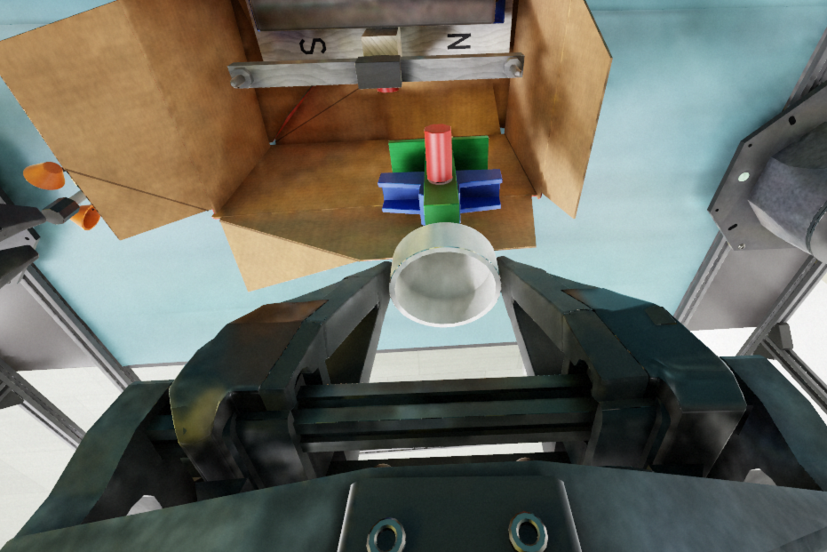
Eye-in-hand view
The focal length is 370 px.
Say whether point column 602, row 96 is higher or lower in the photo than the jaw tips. Higher
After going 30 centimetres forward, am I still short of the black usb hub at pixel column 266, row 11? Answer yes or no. No
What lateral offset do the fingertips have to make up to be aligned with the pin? Left: 0.2 centimetres
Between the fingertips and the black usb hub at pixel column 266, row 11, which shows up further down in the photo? The fingertips
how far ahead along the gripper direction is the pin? 4.1 centimetres
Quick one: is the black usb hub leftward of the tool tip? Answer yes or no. Yes
